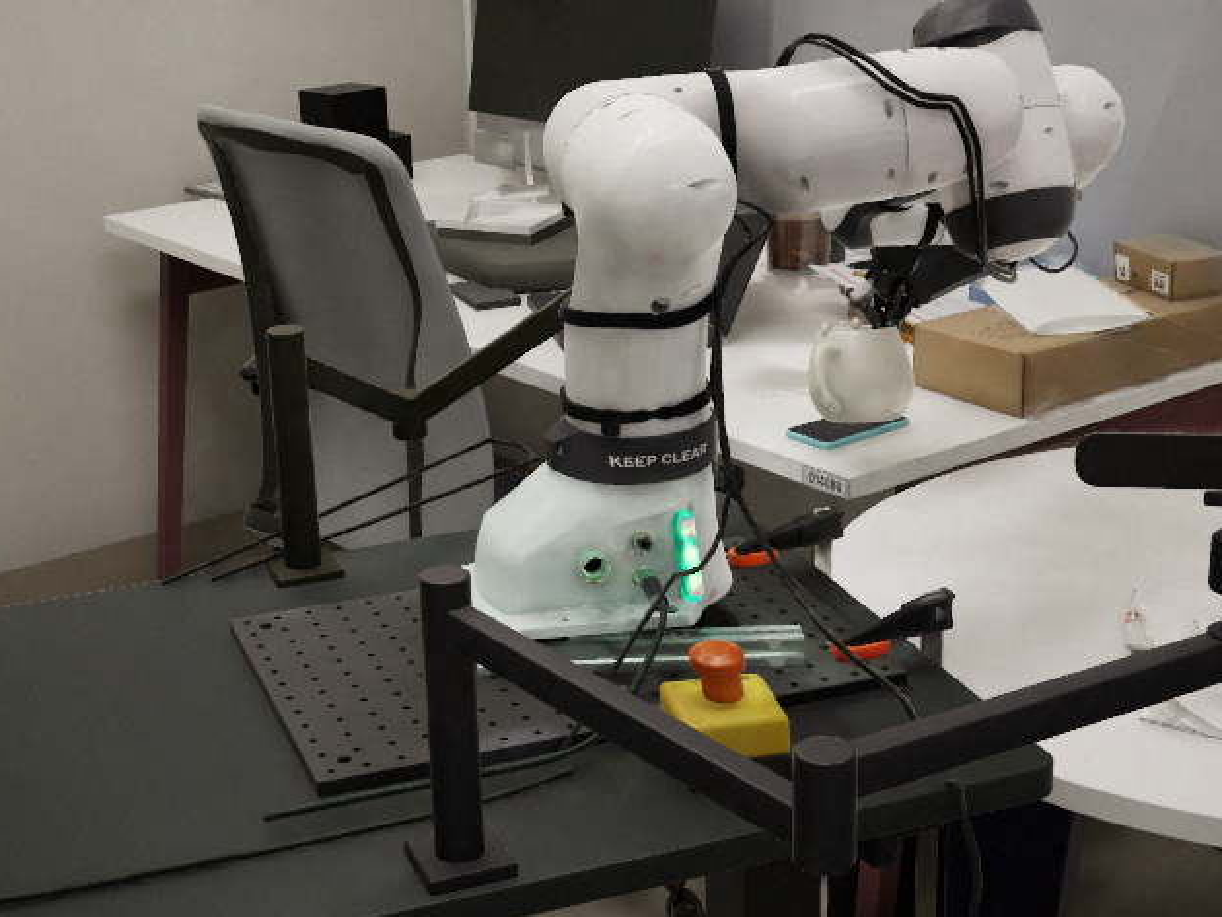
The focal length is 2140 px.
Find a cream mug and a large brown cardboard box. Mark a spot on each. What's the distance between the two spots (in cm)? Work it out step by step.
Cream mug: pixel (845, 359), depth: about 229.8 cm
Large brown cardboard box: pixel (1024, 376), depth: about 249.4 cm
Difference in the image plane: about 23.4 cm
Depth difference = 249.4 - 229.8 = 19.6 cm
Total distance = sqrt(difference in the image plane^2 + depth difference^2) = sqrt(23.4^2 + 19.6^2) = 30.5 cm
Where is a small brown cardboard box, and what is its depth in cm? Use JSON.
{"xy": [1178, 261], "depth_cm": 266.0}
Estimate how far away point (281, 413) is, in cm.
179.7
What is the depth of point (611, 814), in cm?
143.9
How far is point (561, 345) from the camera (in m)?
2.85
